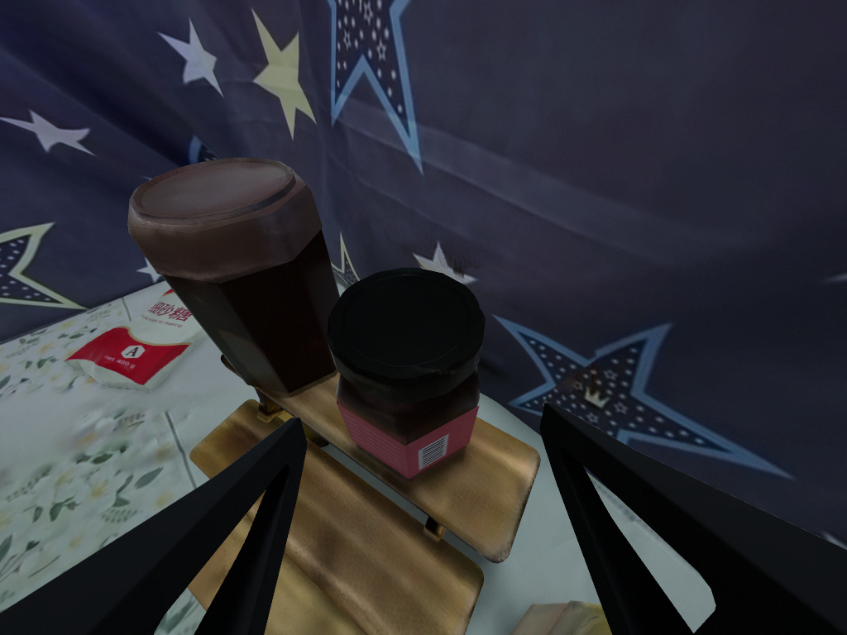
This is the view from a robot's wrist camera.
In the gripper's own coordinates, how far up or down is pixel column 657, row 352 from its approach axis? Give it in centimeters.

down: 3

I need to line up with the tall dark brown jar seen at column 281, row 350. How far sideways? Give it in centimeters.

left: 7

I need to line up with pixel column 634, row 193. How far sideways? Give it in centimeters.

right: 11

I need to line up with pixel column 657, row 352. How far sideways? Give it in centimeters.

right: 16

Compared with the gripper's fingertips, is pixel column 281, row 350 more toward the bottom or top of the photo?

top

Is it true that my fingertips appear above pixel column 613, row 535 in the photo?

yes

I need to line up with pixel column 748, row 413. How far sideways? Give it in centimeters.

right: 20

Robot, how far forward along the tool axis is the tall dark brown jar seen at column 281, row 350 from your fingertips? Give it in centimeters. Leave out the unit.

5

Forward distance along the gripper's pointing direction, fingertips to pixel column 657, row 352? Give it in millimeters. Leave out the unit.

79

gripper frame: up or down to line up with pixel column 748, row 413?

down

